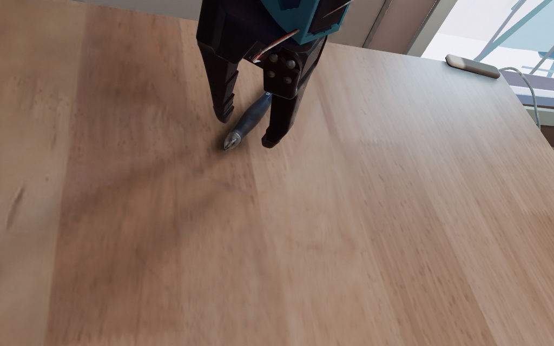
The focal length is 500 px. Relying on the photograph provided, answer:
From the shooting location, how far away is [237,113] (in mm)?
372

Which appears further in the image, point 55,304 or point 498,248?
point 498,248

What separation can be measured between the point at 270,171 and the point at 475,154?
0.200 meters

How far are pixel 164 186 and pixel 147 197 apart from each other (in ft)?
0.045

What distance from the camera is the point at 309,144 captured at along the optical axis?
377mm

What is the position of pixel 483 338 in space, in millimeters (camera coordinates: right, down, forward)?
(129, 104, 315)

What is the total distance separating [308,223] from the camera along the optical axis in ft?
1.076

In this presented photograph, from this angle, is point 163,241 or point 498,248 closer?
point 163,241

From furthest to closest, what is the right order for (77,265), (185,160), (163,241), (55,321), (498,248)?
(498,248)
(185,160)
(163,241)
(77,265)
(55,321)

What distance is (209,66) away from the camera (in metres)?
0.306

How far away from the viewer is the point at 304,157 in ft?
1.200

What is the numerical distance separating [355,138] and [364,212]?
73mm

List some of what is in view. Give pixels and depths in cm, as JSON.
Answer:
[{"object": "rounded bar", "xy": [494, 74], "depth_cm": 53.0}]

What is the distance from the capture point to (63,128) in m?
0.312

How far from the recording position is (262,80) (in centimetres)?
40.6

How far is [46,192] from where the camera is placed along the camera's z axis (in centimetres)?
28.1

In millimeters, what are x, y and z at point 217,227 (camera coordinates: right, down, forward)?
(-36, 33, 303)

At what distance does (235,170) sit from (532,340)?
224 mm
